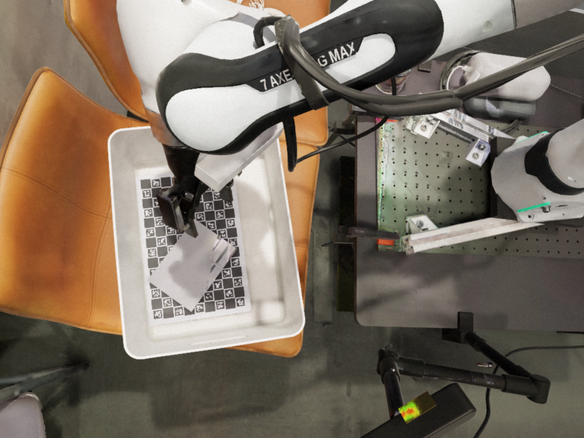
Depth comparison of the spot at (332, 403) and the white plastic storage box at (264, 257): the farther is the spot at (332, 403).
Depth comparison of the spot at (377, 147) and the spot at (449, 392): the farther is the spot at (377, 147).
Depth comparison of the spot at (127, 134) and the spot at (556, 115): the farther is the spot at (556, 115).
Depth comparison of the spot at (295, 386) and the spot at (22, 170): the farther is the spot at (295, 386).
